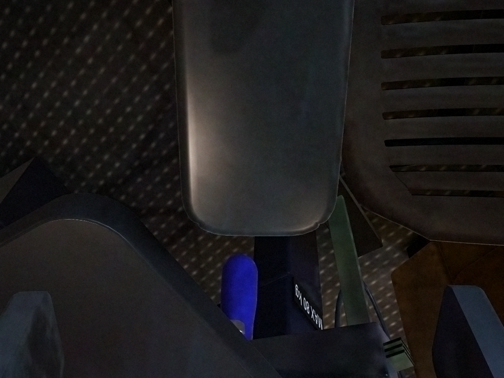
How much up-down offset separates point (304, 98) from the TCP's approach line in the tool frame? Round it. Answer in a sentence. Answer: To line the gripper up with point (304, 98) in its own frame, it must move 2 cm up.
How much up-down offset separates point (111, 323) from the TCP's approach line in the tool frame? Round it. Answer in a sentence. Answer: To line the gripper up with point (111, 323) in its own frame, it must move 8 cm down.
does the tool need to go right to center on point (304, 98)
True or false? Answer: True.
